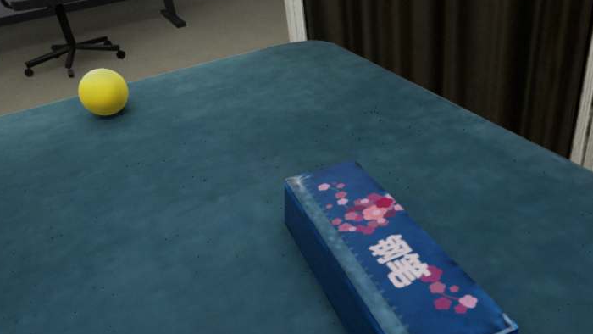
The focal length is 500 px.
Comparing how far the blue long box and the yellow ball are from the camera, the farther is the yellow ball.
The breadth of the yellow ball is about five centimetres.
